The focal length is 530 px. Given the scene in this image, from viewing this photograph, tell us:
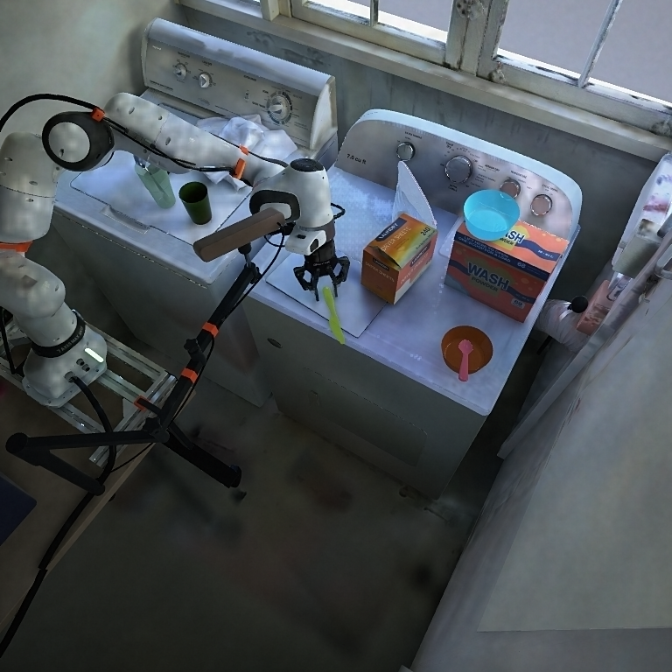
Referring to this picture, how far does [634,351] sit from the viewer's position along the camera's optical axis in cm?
91.5

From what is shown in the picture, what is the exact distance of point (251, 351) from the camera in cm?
184.7

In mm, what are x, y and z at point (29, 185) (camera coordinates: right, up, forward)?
(-587, 289, 1007)

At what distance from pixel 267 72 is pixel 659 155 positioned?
111.6 centimetres

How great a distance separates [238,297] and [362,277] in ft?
1.34

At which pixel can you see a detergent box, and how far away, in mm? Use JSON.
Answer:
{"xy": [490, 266], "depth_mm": 1209}

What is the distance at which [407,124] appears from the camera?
1440 millimetres

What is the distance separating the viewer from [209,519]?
1.98m

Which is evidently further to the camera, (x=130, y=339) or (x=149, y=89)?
(x=130, y=339)

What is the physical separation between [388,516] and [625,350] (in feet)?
4.02

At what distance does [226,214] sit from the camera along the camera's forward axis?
1.52 metres

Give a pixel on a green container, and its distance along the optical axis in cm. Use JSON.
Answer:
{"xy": [195, 204], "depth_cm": 140.8}

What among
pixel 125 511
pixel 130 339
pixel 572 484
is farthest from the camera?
pixel 130 339

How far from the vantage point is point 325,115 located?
1578 millimetres

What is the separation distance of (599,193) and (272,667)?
1831 mm

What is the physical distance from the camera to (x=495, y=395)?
3.971ft

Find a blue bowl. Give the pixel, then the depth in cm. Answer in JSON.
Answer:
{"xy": [500, 217], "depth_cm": 119.2}

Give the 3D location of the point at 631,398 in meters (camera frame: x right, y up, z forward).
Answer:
(0.447, -0.095, 0.796)

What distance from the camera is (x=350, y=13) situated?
1.60 metres

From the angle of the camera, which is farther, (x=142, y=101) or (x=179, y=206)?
(x=179, y=206)
